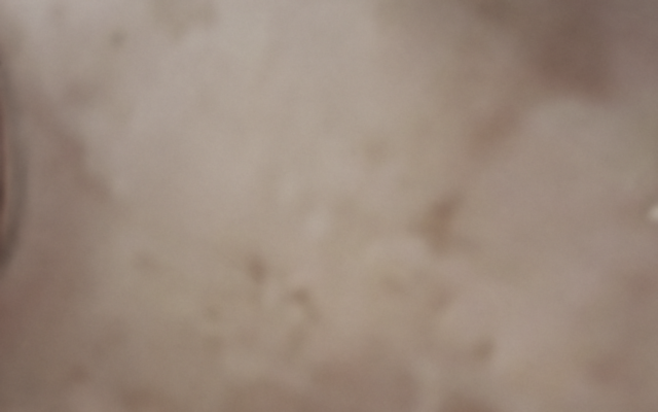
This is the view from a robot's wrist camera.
**Question:** Say the depth of the spot at (x=521, y=361). Spell it out.
**Answer:** one hundred thirty-seven millimetres

**Question:** Estimate how far from the lens the spot at (x=504, y=29) is. Spell it out.
**Answer:** one hundred thirty-four millimetres

**Question:** Kindly provide the distance between the spot at (x=144, y=88) and the spot at (x=278, y=272). Spell it out.
**Answer:** ninety-three millimetres

**Question:** Is the spot at (x=72, y=185) more distant from the camera than 70 millimetres? Write 1 for yes and 0 for no.
**Answer:** 1

**Question:** How far do you reckon the spot at (x=141, y=184) is from the spot at (x=72, y=185)? Spell it out.
**Answer:** thirty-one millimetres

**Question:** So how far away from us is the spot at (x=141, y=184) in this picture? Spell it out.
**Answer:** one hundred fifty millimetres

